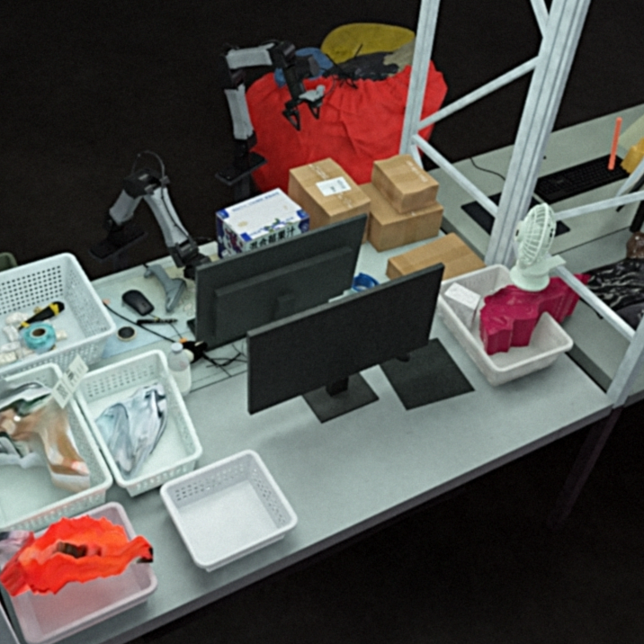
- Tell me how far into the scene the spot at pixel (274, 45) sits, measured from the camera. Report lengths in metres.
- 2.92 m
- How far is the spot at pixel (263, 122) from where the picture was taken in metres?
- 3.85 m
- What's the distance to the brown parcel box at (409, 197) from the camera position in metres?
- 2.92 m
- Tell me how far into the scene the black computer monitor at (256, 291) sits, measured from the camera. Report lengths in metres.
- 2.46 m
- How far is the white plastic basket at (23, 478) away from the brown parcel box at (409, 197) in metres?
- 1.53 m
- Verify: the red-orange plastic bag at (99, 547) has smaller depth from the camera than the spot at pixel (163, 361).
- yes
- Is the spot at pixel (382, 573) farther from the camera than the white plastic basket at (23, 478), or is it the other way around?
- the spot at pixel (382, 573)
